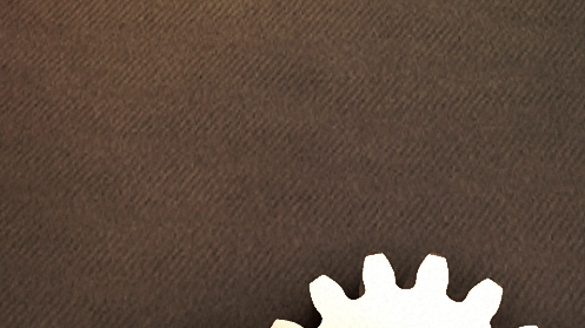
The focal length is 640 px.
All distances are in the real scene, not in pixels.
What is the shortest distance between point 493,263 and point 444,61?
1.56 inches

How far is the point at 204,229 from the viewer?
0.118 meters

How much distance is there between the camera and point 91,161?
124 millimetres

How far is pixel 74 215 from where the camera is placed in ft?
0.397

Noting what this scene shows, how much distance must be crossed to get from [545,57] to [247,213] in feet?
0.212

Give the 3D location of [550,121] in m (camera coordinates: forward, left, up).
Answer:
(0.118, -0.049, 0.008)

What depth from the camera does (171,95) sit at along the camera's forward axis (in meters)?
0.126

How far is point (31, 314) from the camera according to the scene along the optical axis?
0.117m

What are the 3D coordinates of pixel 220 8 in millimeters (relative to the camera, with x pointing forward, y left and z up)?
(130, 14, 31)

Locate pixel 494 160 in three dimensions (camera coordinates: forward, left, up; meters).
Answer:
(0.117, -0.038, 0.001)

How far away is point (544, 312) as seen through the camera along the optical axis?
4.32 inches

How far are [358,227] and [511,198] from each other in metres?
0.029

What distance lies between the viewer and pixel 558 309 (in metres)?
0.110

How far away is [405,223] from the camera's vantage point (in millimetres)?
116

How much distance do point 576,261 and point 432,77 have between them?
0.043 metres

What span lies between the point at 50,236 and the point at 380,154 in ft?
0.203

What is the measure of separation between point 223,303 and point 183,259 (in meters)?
0.011

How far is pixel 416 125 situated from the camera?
120 mm
